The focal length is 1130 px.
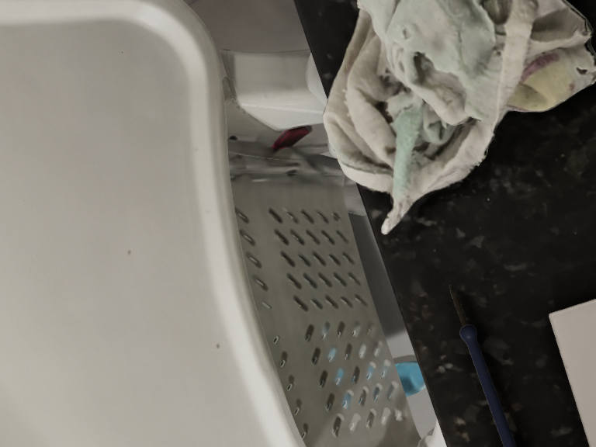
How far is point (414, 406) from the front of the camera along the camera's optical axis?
5.642 ft

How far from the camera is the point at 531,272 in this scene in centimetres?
60.2

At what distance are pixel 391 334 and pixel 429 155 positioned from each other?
3.781ft

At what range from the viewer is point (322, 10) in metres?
0.68

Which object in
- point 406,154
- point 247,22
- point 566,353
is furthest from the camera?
point 247,22

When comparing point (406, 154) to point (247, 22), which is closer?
point (406, 154)

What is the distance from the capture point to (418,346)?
627 millimetres

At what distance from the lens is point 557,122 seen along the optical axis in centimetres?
60.6

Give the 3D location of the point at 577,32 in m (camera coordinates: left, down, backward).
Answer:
(-0.140, -0.095, -0.567)

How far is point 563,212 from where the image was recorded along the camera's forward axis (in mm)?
598

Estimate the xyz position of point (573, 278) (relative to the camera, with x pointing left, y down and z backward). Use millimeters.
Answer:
(-144, 29, -592)

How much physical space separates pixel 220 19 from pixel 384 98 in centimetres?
61.0

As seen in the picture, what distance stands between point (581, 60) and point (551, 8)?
0.03 meters

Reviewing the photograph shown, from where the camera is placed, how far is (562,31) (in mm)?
572

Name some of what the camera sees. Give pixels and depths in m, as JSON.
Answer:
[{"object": "blue screwdriver", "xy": [500, 421], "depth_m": 0.588}]

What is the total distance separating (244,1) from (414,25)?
2.089 ft

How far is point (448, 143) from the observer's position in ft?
2.01

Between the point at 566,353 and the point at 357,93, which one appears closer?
the point at 566,353
